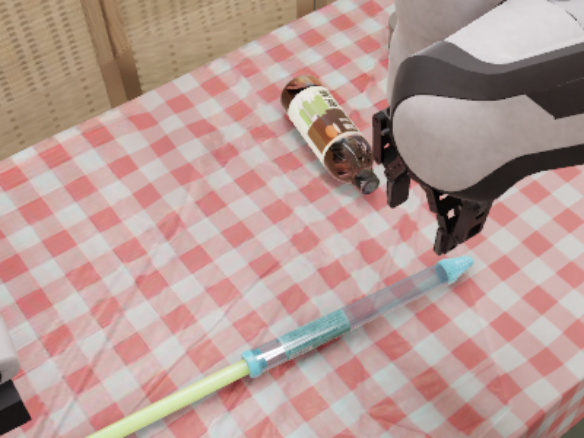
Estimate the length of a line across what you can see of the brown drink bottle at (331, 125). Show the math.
Physical size ≈ 6.2 cm
Edge pixels: (308, 143), (345, 115)
Apparent size = sqrt((345 - 308)^2 + (143 - 115)^2) = 46 px
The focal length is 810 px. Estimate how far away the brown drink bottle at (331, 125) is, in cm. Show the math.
Distance from the camera = focal length * physical size / apparent size = 810 * 6.2 / 46 = 109.2 cm
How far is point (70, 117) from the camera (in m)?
1.371
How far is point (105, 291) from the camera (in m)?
0.964
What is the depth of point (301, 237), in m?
1.025
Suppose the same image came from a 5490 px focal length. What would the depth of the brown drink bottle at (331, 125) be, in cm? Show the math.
Distance from the camera = focal length * physical size / apparent size = 5490 * 6.2 / 46 = 740.0 cm
